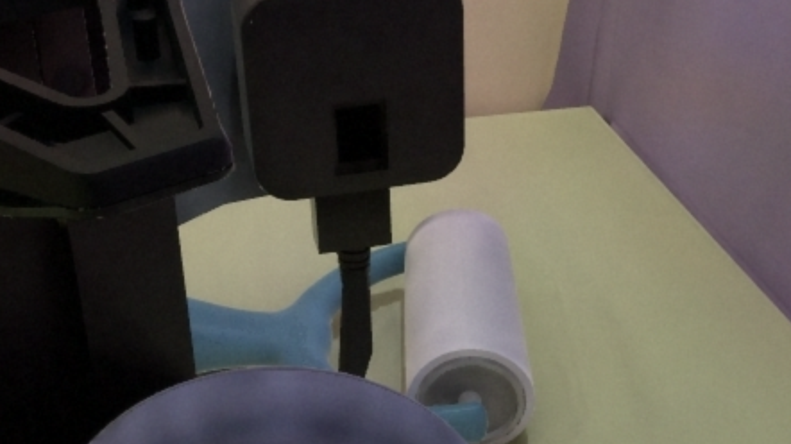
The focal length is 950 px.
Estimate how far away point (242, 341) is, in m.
0.379
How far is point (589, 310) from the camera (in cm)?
41.9
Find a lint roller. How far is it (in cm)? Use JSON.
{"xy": [453, 294], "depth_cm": 36.0}
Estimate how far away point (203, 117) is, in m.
0.081
